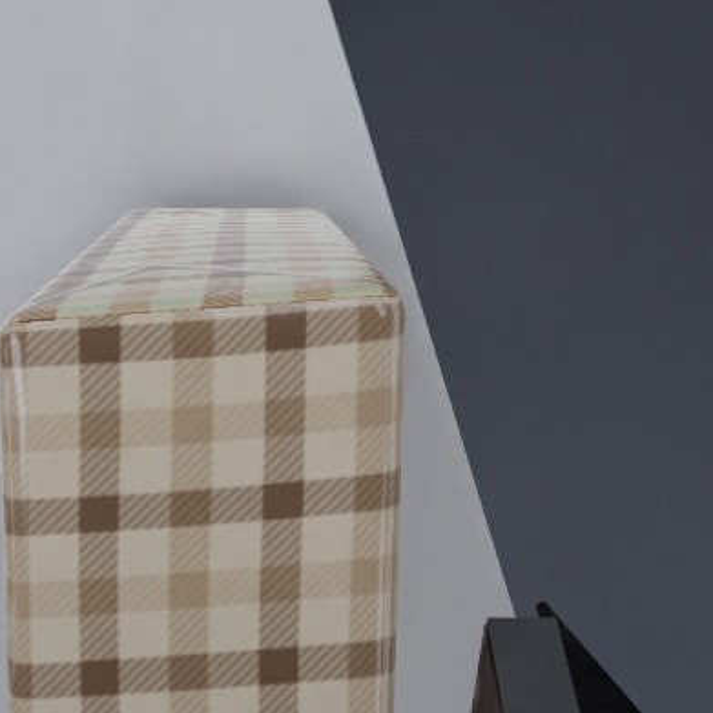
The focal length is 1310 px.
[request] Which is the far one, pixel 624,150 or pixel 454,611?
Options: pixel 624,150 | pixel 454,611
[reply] pixel 624,150
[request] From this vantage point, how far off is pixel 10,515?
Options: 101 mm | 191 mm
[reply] 101 mm
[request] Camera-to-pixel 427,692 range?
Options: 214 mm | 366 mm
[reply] 214 mm
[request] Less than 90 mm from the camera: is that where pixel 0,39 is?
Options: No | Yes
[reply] No
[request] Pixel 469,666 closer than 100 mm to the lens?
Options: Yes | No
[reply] No
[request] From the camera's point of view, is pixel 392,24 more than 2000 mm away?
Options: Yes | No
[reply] No
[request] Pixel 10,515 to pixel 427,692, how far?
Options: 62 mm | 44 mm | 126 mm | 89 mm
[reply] 126 mm
